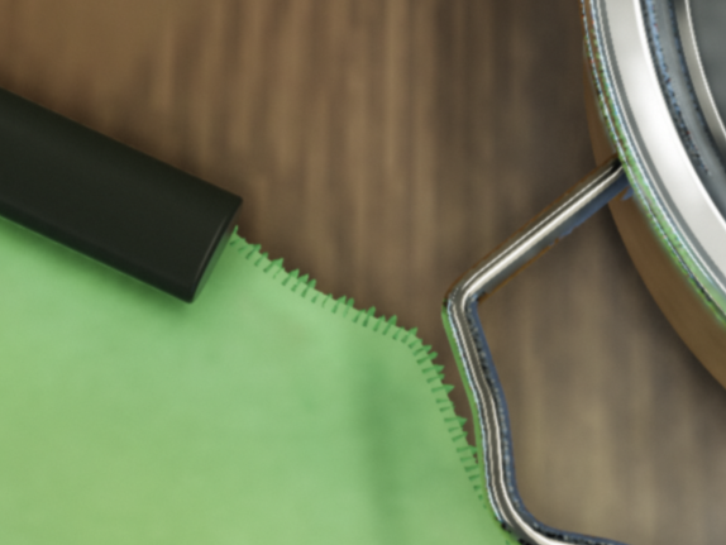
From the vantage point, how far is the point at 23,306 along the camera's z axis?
237mm

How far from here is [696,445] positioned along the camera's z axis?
0.788 feet

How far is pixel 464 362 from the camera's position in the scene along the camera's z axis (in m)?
0.215

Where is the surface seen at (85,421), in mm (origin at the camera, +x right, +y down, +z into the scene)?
(-25, 14, 235)

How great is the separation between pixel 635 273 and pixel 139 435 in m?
0.050

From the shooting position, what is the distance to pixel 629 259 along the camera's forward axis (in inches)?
9.64

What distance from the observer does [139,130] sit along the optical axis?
245 mm

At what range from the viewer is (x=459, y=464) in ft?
0.776

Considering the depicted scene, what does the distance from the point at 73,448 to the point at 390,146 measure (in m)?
0.042

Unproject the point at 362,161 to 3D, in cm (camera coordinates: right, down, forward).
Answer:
(0.0, -1.1, 24.5)

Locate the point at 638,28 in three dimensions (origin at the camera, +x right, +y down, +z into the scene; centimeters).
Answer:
(2.3, -2.0, 21.4)

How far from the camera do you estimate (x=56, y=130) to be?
23.6cm

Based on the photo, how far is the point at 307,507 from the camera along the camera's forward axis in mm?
234

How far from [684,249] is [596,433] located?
35 millimetres

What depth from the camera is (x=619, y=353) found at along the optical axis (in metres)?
0.242
